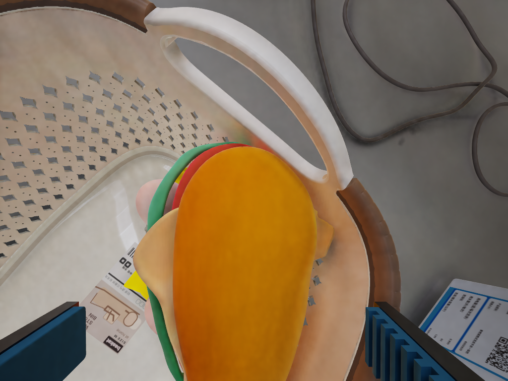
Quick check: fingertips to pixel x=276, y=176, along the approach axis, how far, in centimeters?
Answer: 3.2 cm
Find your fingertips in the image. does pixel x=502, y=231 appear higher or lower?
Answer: higher
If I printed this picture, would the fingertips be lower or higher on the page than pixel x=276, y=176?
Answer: lower
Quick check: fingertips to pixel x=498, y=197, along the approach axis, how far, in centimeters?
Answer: 25.2 cm
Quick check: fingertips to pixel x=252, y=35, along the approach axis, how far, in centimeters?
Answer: 1.9 cm
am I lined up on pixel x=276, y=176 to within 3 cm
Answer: no
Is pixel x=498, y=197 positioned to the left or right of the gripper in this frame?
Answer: right
